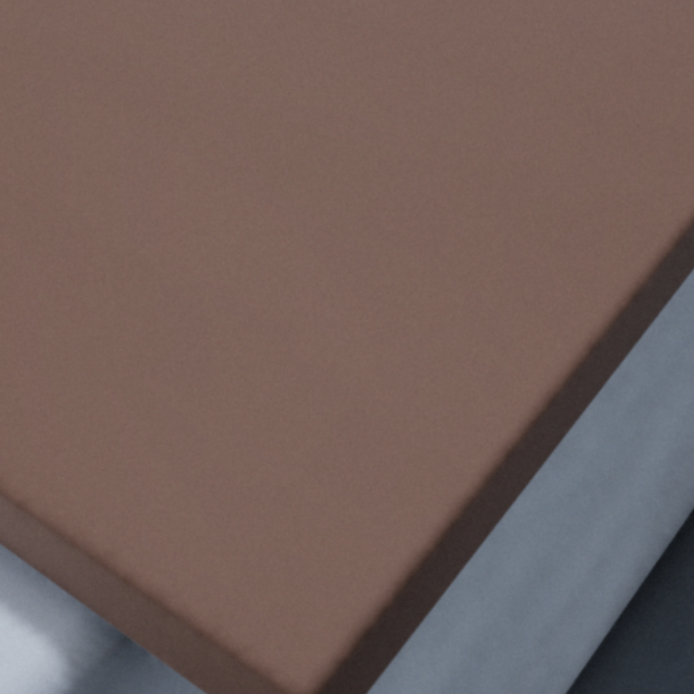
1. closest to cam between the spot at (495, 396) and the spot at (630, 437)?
the spot at (495, 396)
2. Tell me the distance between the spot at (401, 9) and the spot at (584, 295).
7.2 cm
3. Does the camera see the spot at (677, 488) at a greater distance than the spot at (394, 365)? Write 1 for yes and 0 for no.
1
